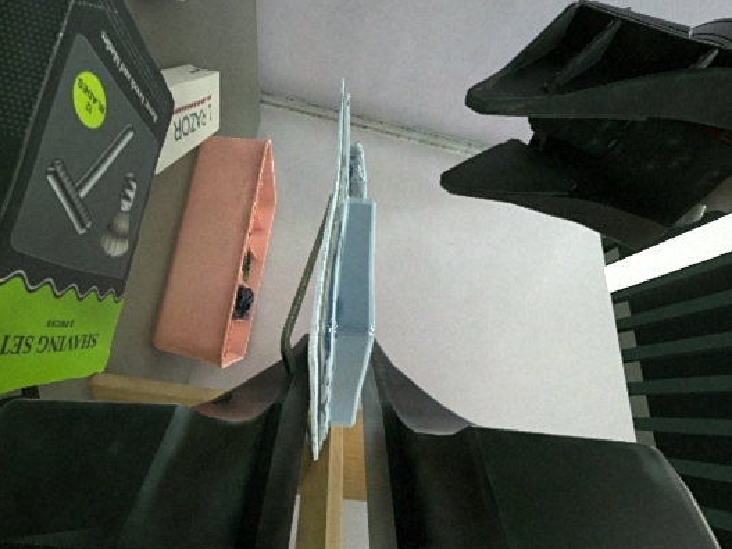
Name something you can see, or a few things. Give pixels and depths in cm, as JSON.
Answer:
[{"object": "pink divided organizer box", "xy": [189, 310], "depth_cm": 38.1}]

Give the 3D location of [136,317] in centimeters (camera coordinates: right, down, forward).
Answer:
(-24.0, 4.6, 33.0)

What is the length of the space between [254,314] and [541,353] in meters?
0.624

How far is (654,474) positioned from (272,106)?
93.6 centimetres

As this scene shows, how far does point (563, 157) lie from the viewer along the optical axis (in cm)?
24.2

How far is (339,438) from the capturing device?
0.285 m

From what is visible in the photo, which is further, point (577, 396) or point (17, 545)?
point (577, 396)

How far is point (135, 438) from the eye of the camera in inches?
1.20

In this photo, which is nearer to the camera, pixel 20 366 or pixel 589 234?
pixel 20 366

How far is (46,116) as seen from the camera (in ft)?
0.395

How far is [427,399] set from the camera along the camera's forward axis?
0.085m

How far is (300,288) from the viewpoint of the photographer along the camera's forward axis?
9.7 centimetres

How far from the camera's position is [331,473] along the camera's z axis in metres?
0.261

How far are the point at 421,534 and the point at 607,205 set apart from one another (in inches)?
8.02

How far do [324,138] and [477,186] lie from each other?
0.728 metres

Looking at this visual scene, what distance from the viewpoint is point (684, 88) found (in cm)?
15.1

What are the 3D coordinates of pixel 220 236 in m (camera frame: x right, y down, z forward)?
(-0.182, -0.045, 0.403)

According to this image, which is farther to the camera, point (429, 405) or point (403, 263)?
point (403, 263)
